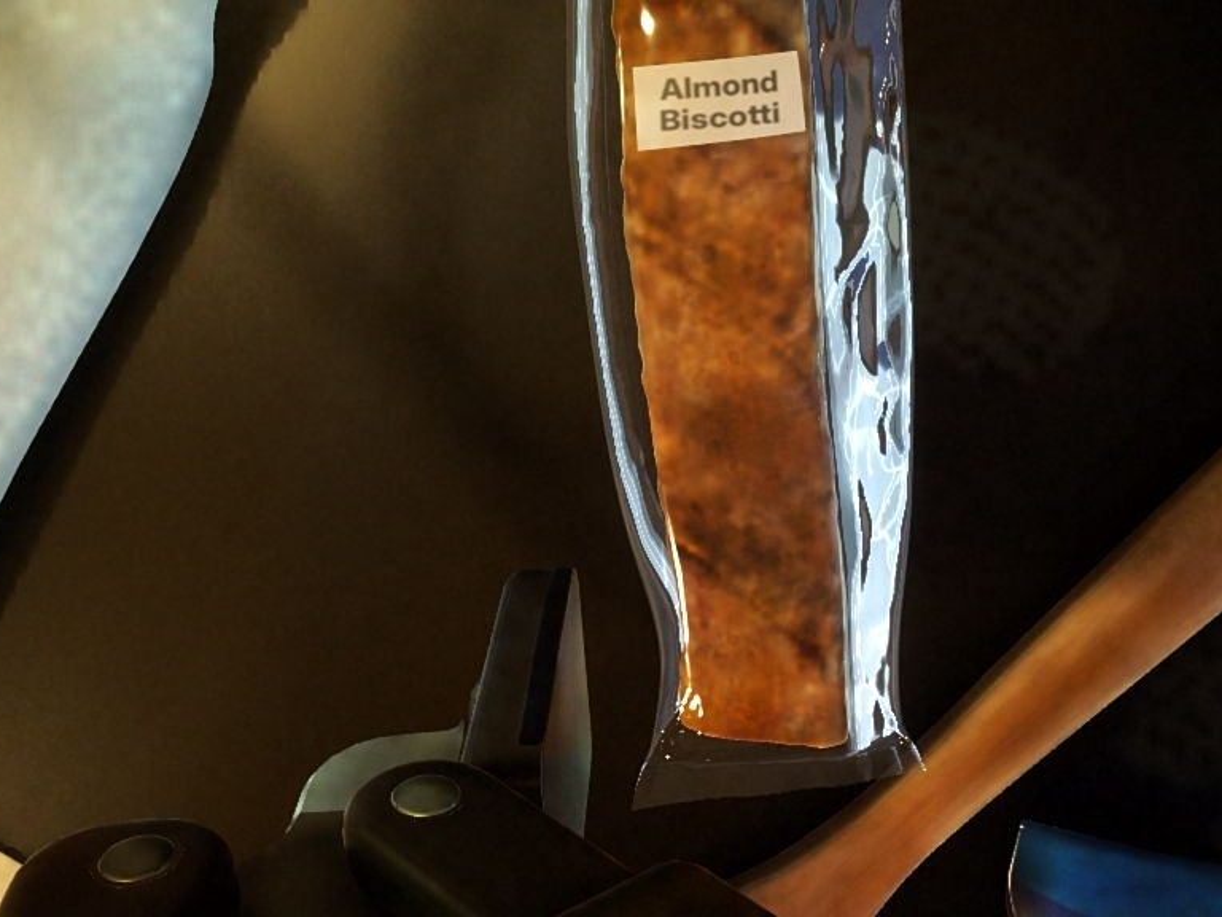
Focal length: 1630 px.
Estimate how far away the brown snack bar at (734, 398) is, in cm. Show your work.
Actual size: about 4.4 cm
Endpoints: (600, 405), (914, 389)
Size in pixels = sqrt((914 - 600)^2 + (405 - 389)^2) = 314 px
Distance from the camera = focal length * actual size / size in pixels = 1630 * 4.4 / 314 = 22.8 cm
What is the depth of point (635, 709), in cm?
25.4
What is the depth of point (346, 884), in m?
0.113
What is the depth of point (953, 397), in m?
0.236
